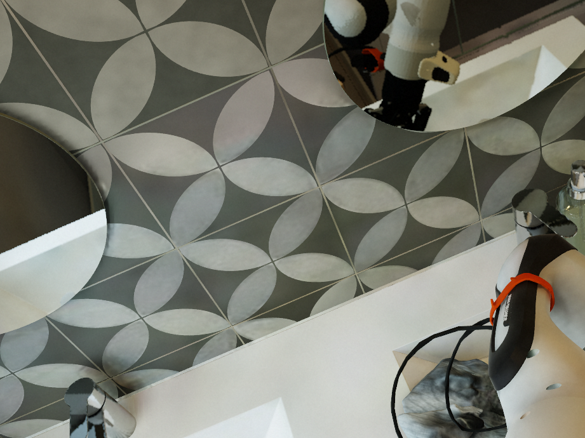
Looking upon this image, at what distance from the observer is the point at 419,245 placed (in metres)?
1.204

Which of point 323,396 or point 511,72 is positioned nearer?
point 511,72

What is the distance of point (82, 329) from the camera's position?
3.682 feet

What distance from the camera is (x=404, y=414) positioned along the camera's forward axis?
3.458 ft

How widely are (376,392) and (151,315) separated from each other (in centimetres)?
37.2

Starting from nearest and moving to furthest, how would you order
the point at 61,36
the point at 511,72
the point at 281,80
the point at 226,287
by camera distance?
the point at 61,36 < the point at 281,80 < the point at 511,72 < the point at 226,287

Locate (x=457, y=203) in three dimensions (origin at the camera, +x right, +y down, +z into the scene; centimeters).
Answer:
(26.0, -2.5, 115.4)

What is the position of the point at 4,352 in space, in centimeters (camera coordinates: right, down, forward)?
(-43.9, 20.4, 111.0)

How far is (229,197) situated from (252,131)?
11.3 cm

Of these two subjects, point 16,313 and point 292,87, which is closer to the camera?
point 292,87

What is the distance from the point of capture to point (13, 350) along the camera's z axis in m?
1.113

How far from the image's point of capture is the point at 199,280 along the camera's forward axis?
3.660 ft

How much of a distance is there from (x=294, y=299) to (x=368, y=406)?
8.34 inches

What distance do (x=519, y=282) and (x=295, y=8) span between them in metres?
0.395

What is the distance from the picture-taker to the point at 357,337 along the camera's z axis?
47.52 inches

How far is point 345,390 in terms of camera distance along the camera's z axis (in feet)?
3.782

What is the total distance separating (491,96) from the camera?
1000 millimetres
